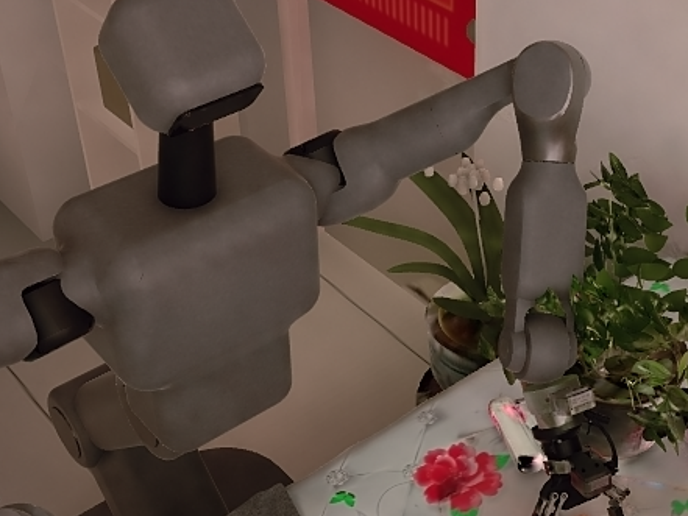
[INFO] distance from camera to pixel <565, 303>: 1.6 m.
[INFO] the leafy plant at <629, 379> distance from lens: 1.7 m.
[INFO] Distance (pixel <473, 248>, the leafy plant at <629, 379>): 0.6 m.
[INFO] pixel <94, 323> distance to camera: 1.5 m.
